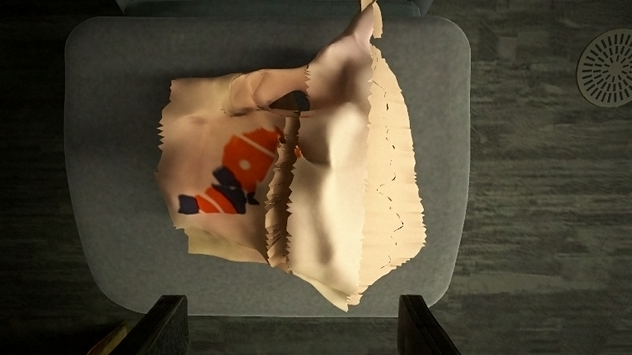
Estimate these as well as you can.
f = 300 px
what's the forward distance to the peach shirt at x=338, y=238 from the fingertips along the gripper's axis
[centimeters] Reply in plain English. Ignoring sideways offset, the peach shirt is ahead of the fingertips along the gripper's pointing direction by 7.6 centimetres.
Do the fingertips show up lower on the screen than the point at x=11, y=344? No.
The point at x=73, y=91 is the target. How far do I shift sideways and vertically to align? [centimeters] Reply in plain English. To line the gripper up with the point at x=73, y=91, it should move 27.2 centimetres to the left and 10.2 centimetres up.
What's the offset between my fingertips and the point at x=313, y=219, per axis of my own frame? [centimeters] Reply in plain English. I can touch the point at x=313, y=219 with my fingertips by moving 0.6 centimetres to the right, 0.7 centimetres up and 8.0 centimetres forward.
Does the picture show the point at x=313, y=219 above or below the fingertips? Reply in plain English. The point at x=313, y=219 appears above the fingertips in the picture.
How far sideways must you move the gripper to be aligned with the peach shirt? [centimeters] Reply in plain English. To be in line with the peach shirt, the fingertips should slide 2.3 centimetres to the right.
